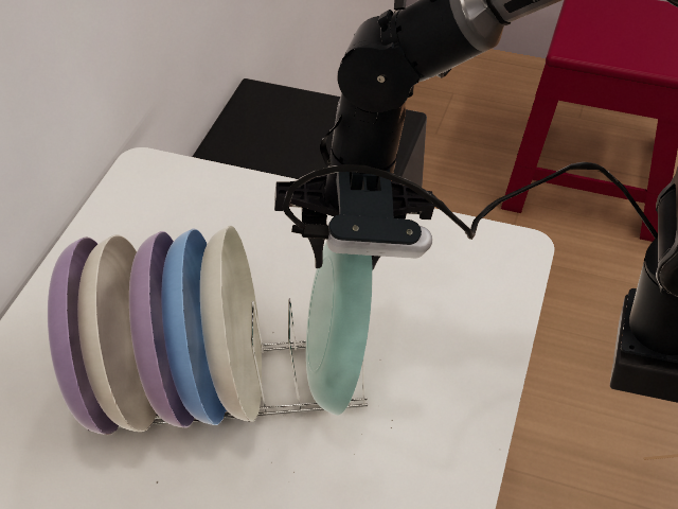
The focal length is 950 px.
depth from camera for the green plate near [344, 298]
(Unit: feet)
Answer:
2.9 ft
depth from camera for the surface at [434, 414]
(Unit: feet)
Answer:
3.3 ft
depth from camera for the surface at [611, 260]
(Unit: feet)
Answer:
7.1 ft
depth from camera for the surface at [561, 192]
(Unit: feet)
Answer:
7.6 ft
depth from camera for the surface at [326, 443]
(Unit: feet)
Answer:
3.2 ft
